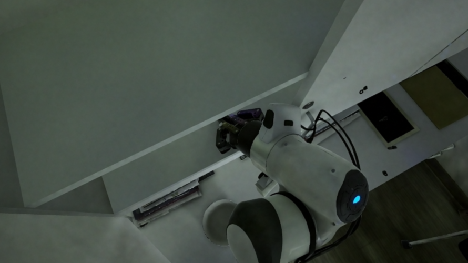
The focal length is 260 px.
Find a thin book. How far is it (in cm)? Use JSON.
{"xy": [142, 209], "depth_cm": 105.5}
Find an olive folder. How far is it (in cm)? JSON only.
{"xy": [427, 90], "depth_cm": 124.8}
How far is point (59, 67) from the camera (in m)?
0.404
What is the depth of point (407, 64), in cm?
58.9
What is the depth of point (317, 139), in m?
1.174
